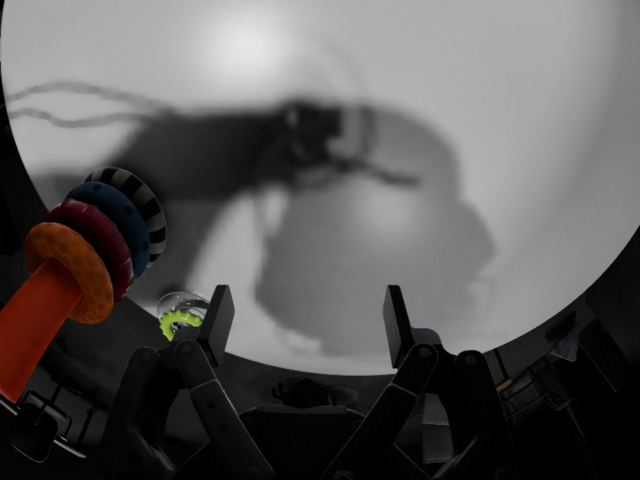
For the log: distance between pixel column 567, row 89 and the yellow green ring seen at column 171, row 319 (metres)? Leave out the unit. 0.446
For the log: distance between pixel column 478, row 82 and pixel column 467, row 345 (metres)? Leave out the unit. 0.329
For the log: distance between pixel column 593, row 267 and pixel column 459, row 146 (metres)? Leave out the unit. 0.328
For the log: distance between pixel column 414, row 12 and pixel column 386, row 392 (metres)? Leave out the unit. 0.224
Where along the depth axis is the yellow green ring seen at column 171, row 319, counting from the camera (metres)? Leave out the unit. 0.252
